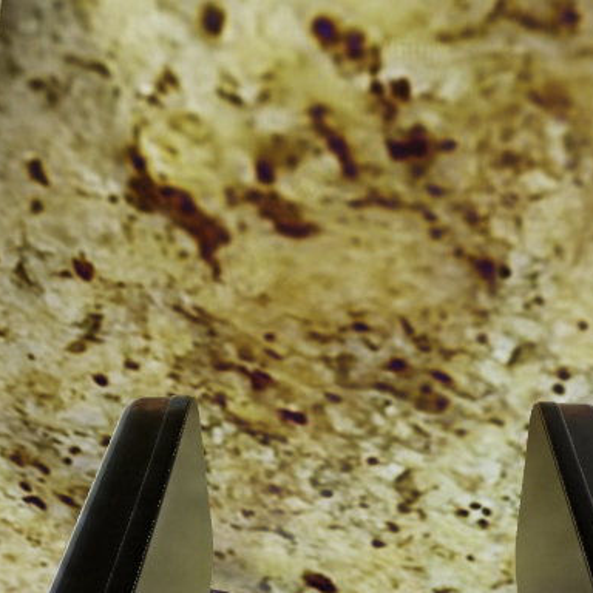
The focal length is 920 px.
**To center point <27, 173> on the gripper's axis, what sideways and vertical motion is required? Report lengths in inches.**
left by 3.3 / down by 0.7

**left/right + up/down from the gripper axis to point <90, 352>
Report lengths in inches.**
left by 3.0 / down by 2.9

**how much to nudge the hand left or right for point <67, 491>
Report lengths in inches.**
left by 3.8

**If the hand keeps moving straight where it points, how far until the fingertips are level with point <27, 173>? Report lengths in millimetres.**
145

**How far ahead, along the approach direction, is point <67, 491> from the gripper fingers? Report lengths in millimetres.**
161

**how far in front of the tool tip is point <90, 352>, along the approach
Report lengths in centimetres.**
15.1

